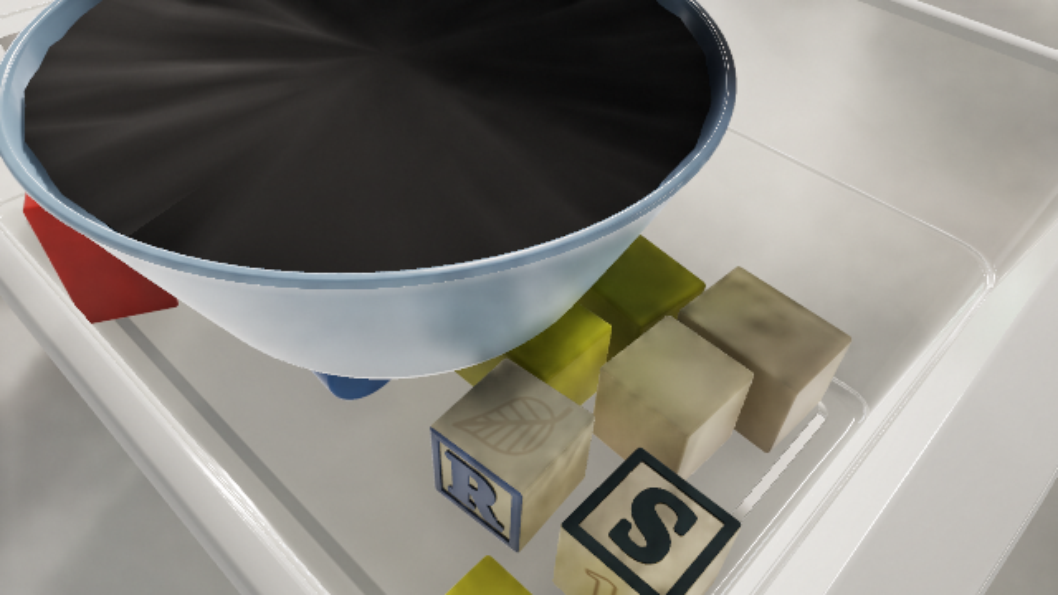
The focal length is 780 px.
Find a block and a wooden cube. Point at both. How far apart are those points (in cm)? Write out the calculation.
Block: at (506, 458), depth ~ 18.6 cm
Wooden cube: at (696, 405), depth ~ 19.9 cm
Difference in the image plane ~ 5.0 cm
Depth difference = 19.9 - 18.6 = 1.3 cm
Straight-line distance = sqrt(difference in the image plane**2 + depth difference**2) = sqrt(5.0**2 + 1.3**2) = 5.2 cm
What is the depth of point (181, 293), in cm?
15.7
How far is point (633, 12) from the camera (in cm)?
21.9
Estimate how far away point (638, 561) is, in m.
0.170
